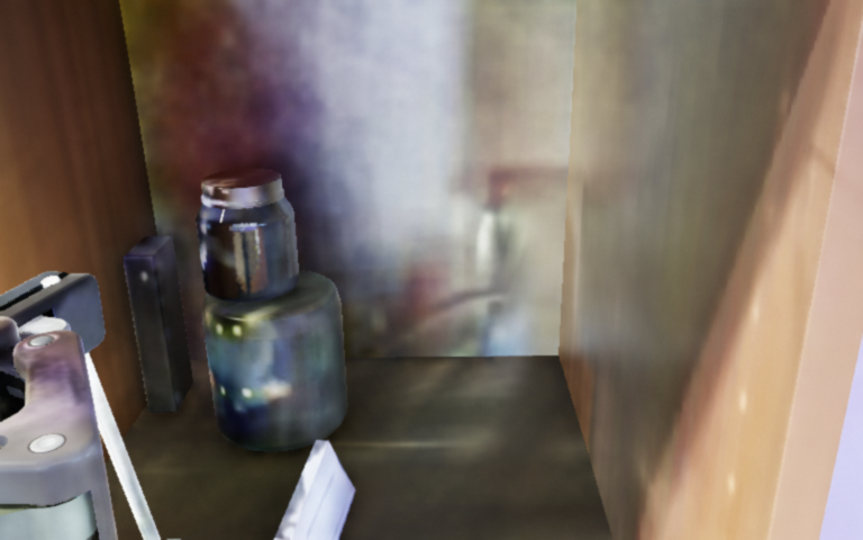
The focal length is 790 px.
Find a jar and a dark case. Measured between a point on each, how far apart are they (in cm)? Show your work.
Jar: pixel (242, 271), depth ≈ 51.3 cm
Dark case: pixel (145, 275), depth ≈ 54.8 cm
Offset across the image ≈ 7.6 cm
Depth offset = 54.8 - 51.3 = 3.5 cm
Total distance = √(offset across the image² + depth offset²) = √(7.6² + 3.5²) = 8.4 cm
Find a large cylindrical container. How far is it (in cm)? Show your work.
Position in the image: (264, 403)
Opposite edges: (269, 299), (290, 449)
Size in pixels = √((290 - 269)² + (449 - 299)²) = 151 px
True size ≈ 10.4 cm
Distance from the camera = focal length × true size / size in pixels = 790 × 10.4 / 151 = 54.4 cm
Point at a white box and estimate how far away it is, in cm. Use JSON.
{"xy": [321, 489], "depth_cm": 45.4}
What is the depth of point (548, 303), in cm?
64.7
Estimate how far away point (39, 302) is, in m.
0.21
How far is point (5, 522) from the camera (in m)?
0.13
